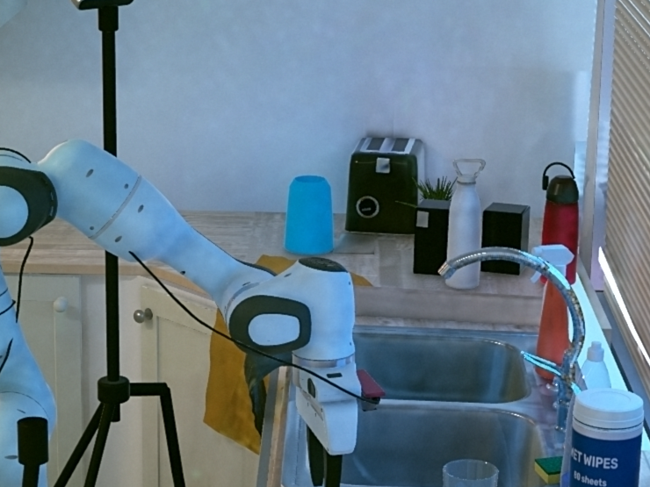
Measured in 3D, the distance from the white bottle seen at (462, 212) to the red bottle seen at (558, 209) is 21 centimeters.
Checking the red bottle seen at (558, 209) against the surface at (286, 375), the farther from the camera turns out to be the red bottle seen at (558, 209).
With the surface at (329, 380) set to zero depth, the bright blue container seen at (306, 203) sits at 165 centimeters.
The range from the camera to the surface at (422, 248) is 401 centimeters.
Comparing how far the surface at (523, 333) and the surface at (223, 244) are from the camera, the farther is the surface at (223, 244).
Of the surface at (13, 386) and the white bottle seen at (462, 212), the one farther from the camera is the white bottle seen at (462, 212).
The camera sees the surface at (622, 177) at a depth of 388 centimeters.
